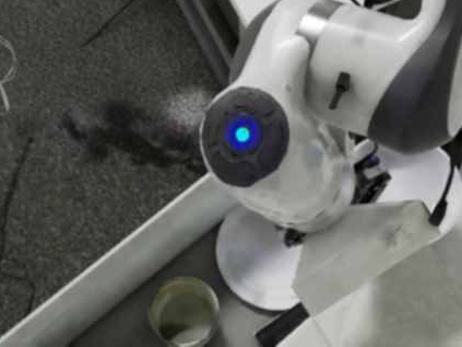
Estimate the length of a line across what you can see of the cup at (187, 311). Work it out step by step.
Physical span ~ 8.8 cm
Edge pixels: (148, 311), (218, 311)
Span in pixels = 218 - 148 = 70 px
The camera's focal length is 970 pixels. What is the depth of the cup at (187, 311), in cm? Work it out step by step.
Depth = focal length * physical span / span in pixels = 970 * 8.8 / 70 = 121.9 cm
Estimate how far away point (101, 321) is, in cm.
124.8
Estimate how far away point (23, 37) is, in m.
2.207
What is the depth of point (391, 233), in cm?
82.4
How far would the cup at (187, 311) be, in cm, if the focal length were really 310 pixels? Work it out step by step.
Depth = focal length * physical span / span in pixels = 310 * 8.8 / 70 = 39.0 cm
